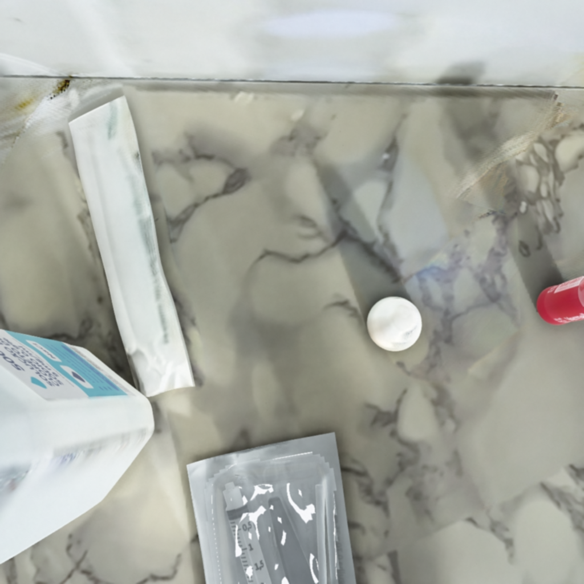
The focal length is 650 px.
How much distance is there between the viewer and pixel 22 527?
0.18 meters

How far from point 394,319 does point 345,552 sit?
10.8 centimetres

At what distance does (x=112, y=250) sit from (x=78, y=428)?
0.14 meters

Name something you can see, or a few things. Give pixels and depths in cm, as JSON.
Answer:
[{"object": "white bottle cap", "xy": [385, 317], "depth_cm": 29.1}, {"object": "long white packet", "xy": [145, 297], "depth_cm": 30.5}]

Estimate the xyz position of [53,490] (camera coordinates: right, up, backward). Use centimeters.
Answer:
(-6.8, -5.6, -18.6)

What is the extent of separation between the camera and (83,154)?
0.32 meters

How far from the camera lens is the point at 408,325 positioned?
285mm

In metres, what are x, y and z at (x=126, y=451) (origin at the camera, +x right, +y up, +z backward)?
(-0.066, -0.064, -0.261)

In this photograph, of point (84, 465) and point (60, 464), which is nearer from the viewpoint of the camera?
point (60, 464)

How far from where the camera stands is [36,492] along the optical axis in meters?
0.17

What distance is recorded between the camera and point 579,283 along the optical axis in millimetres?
272

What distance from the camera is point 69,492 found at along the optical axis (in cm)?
20.8

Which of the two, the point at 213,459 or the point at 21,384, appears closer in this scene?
the point at 21,384

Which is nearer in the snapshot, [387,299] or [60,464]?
[60,464]

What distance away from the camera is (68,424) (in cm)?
18.0

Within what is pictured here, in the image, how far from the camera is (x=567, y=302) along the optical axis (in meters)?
0.28

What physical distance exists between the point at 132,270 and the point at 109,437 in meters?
0.11

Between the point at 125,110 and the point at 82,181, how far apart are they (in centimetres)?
4.1
